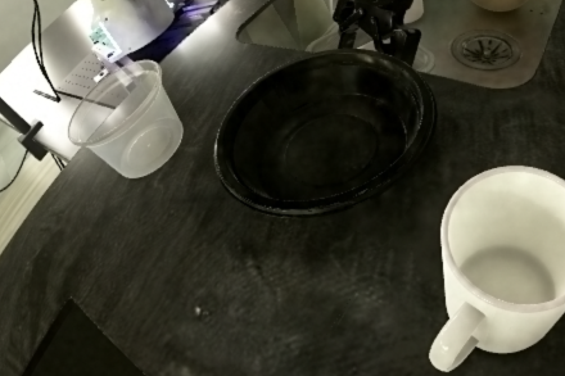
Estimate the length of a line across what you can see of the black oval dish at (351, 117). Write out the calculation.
Physical size: about 17.8 cm
Edge pixels: (215, 169), (433, 96)
Size in the image = sqrt((433 - 215)^2 + (169 - 96)^2) = 230 px
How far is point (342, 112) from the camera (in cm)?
37.8
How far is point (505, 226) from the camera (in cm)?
24.2
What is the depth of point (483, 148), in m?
0.32
